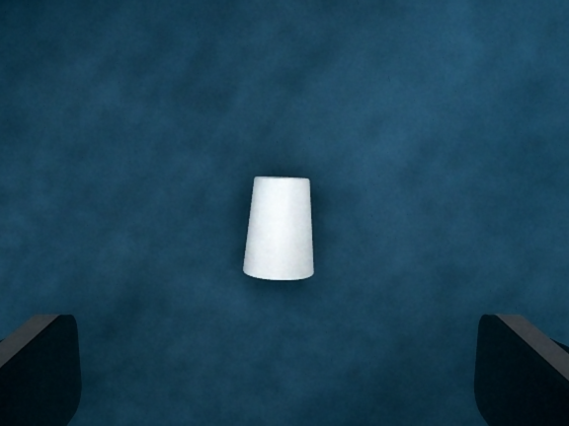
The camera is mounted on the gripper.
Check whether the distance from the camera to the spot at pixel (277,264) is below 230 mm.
Yes.
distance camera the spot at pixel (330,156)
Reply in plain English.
The depth is 148 mm.
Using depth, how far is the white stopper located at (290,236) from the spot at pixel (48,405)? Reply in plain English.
Estimated: 68 mm.
